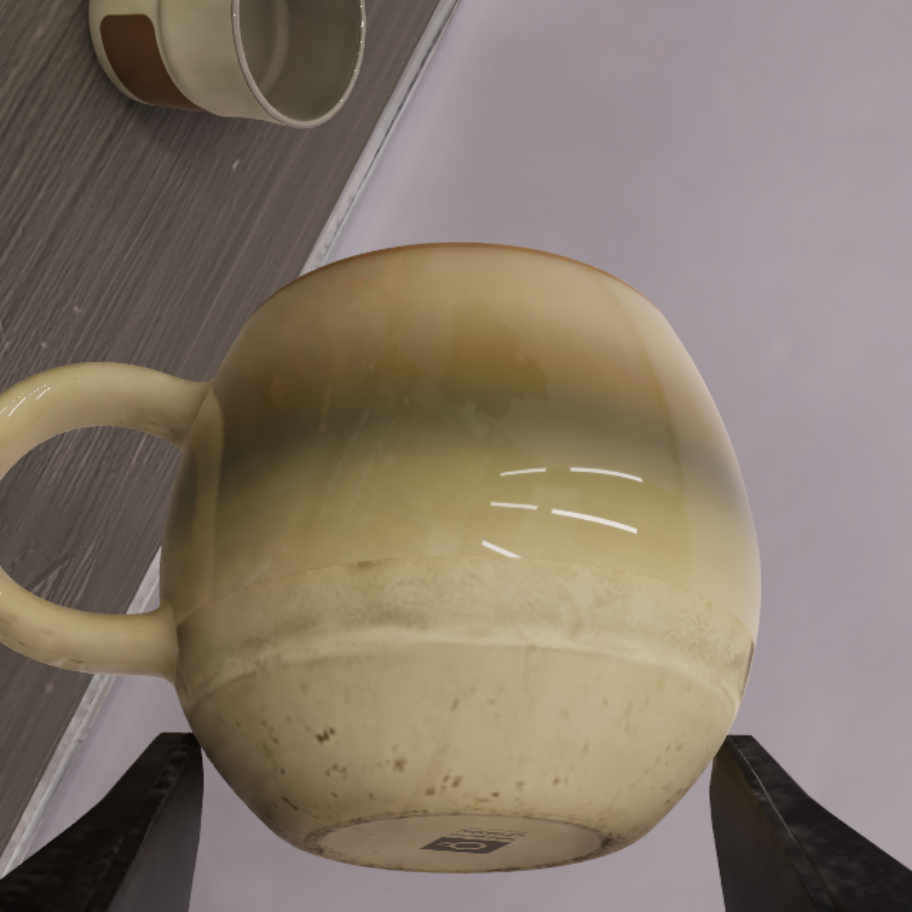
I need to point straight at the cream cup at x=250, y=32. How much left/right, how much up/down? In centimetres, please.
left: 7.9 centimeters, up: 16.6 centimeters
